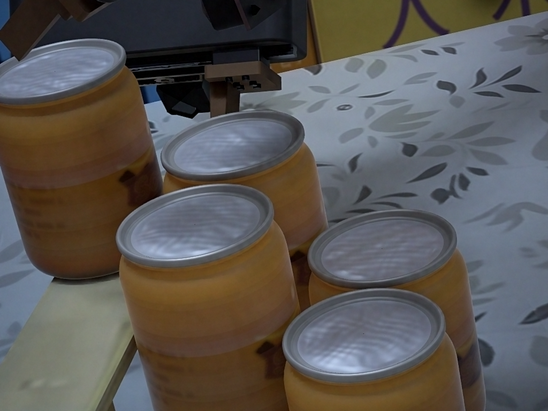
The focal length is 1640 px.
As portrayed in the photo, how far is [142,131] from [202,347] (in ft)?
0.388

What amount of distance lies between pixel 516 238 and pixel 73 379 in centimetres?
36.6

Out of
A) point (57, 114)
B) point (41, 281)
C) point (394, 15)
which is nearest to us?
point (57, 114)

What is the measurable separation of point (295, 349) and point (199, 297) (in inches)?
1.63

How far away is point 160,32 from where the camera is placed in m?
0.761

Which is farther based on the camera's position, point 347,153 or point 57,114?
point 347,153

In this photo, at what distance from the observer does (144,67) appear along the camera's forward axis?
771 millimetres

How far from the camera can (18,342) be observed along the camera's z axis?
66.3 centimetres

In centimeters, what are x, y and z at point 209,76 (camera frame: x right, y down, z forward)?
(-3.0, -5.9, 75.5)

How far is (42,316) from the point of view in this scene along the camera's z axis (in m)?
0.680

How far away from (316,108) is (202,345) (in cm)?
54.6

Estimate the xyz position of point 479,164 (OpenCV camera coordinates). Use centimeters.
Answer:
(12.8, -2.6, 101.7)

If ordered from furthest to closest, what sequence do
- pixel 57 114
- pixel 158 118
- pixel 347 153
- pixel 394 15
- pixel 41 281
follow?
1. pixel 394 15
2. pixel 158 118
3. pixel 347 153
4. pixel 41 281
5. pixel 57 114

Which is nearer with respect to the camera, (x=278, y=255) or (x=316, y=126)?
(x=278, y=255)

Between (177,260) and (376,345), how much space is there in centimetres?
7.9

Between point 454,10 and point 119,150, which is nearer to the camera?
point 119,150

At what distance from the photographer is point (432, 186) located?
1001mm

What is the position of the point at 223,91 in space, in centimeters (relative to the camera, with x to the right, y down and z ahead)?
(-2.3, -5.3, 76.1)

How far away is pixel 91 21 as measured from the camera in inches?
30.35

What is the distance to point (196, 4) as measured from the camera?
75.7cm

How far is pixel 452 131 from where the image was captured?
106.7 centimetres

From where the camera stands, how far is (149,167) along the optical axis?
0.696 m

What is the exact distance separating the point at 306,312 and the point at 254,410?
0.043m
